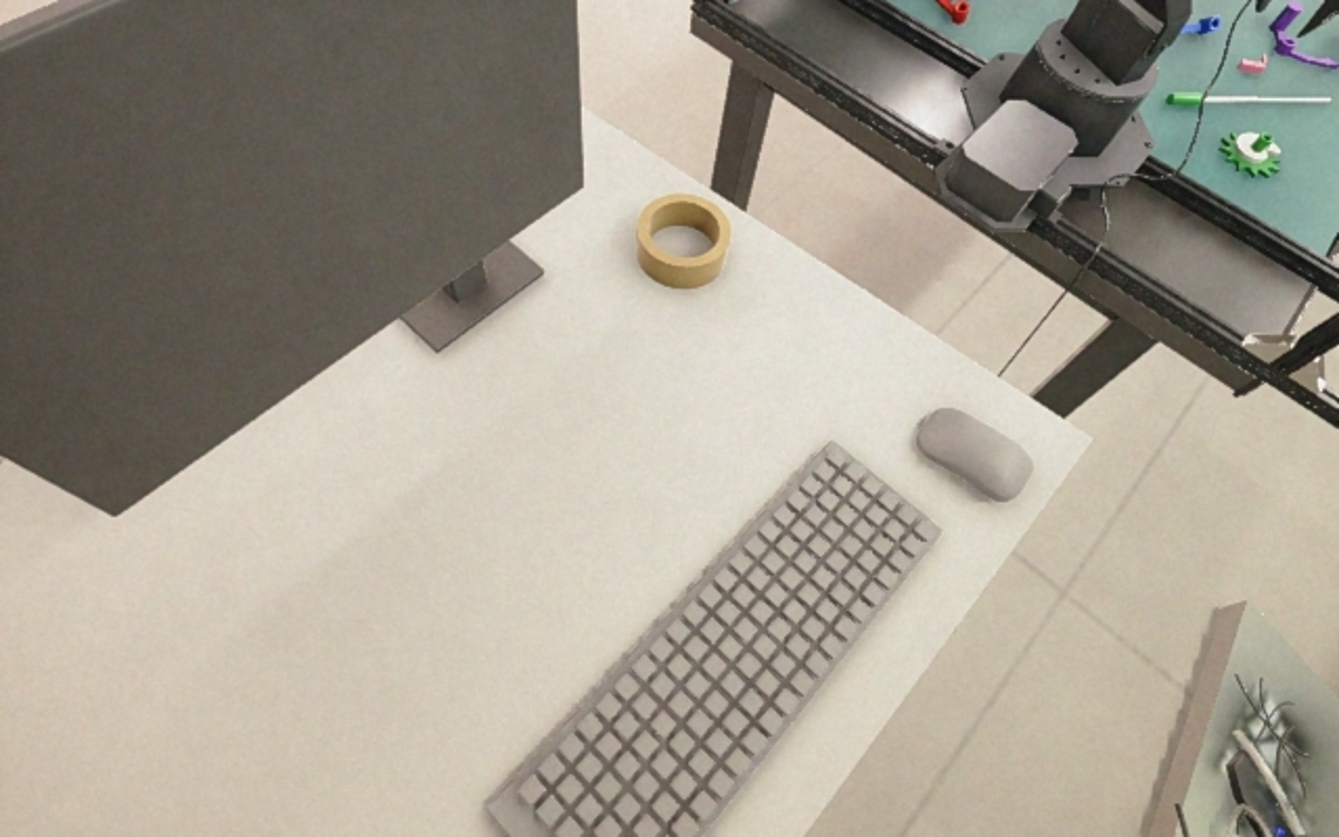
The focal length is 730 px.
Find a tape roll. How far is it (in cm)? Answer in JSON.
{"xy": [697, 208], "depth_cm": 75.0}
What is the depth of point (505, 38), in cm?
49.8
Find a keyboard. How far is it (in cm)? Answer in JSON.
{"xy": [706, 716], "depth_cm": 54.5}
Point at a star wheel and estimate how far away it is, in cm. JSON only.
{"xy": [1243, 149], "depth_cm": 85.0}
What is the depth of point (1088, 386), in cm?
91.9
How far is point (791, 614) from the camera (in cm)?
58.4
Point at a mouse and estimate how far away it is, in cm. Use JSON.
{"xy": [999, 453], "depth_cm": 64.5}
